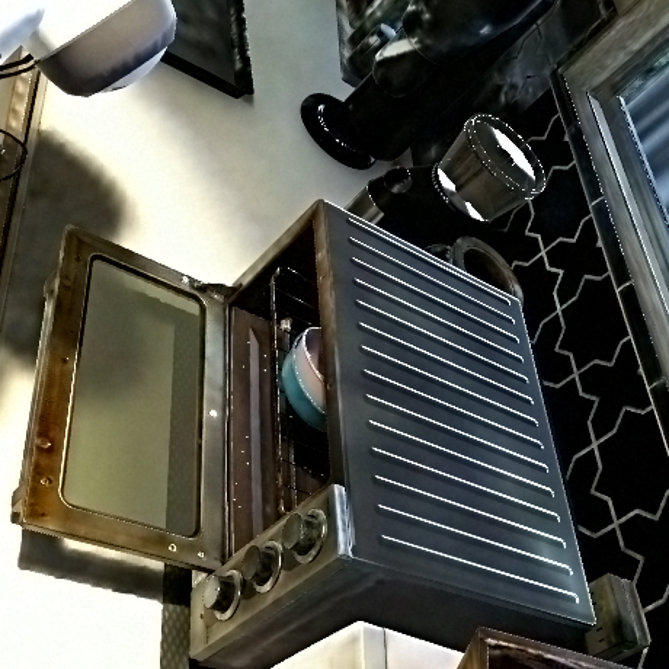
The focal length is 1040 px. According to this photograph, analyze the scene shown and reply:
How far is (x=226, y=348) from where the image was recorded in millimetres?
1143

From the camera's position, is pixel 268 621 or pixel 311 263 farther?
pixel 311 263

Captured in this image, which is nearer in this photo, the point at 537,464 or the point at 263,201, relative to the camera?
the point at 537,464

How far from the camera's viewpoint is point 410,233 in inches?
57.46

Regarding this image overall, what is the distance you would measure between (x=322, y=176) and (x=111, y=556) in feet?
2.546

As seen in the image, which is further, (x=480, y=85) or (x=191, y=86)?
(x=480, y=85)

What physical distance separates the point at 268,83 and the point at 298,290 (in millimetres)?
596

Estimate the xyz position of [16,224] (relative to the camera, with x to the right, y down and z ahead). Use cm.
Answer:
(-35.1, -12.2, 117.7)

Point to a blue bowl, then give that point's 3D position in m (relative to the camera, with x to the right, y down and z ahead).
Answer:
(311, 416), at (-0.021, 0.080, 1.020)

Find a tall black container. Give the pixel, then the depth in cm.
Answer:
(479,19), 146.1 cm

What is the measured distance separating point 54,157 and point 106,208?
0.276 ft

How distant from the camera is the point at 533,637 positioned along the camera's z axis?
0.978 m

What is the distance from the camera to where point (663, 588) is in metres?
1.088

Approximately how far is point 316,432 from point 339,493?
1.015 ft

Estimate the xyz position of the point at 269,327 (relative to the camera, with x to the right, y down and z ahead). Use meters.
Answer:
(-0.074, -0.008, 1.203)

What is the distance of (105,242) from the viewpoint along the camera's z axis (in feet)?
3.656

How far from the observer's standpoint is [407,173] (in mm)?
1430

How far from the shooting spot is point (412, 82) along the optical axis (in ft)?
5.190

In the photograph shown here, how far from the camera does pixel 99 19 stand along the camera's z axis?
688 mm
